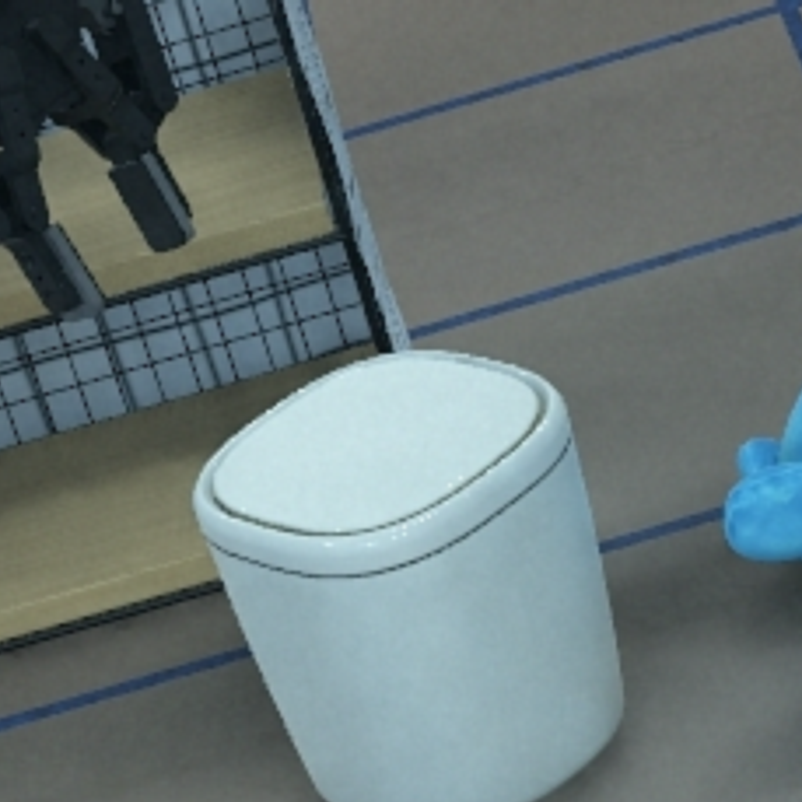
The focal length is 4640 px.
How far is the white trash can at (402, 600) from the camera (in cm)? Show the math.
Actual span ≈ 13.7 cm
Opposite edges: (256, 659), (591, 525)
Span in pixels = sqrt((591 - 256)^2 + (659 - 525)^2) = 361 px
Depth = focal length * actual span / span in pixels = 4640 * 13.7 / 361 = 176.1 cm
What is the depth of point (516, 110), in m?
2.298
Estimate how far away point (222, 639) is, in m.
1.932
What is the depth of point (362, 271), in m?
1.892
